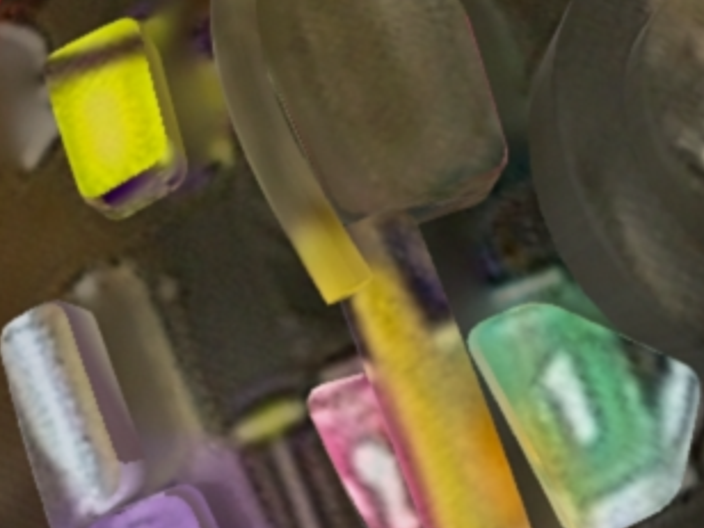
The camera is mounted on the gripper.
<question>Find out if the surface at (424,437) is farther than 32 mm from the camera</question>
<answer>Yes.</answer>
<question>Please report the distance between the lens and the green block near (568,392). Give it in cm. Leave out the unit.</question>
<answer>8.3</answer>
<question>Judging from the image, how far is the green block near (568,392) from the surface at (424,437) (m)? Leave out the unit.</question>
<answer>0.022</answer>
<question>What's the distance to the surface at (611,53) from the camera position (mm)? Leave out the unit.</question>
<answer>82</answer>
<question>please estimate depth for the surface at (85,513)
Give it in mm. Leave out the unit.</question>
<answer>78</answer>
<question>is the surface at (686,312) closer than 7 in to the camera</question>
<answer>Yes.</answer>
